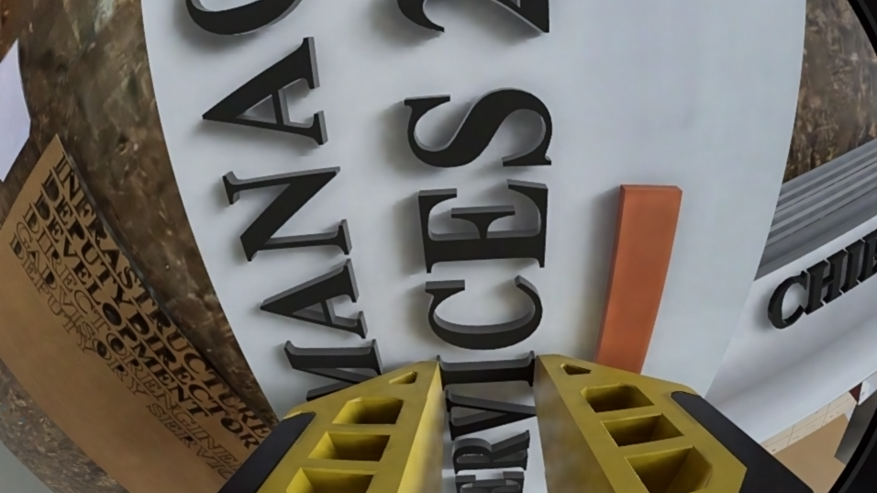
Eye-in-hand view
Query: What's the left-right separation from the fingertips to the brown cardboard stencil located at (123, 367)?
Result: left by 9.6 inches
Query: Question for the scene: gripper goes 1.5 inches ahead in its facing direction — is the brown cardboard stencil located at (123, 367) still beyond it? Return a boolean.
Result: true
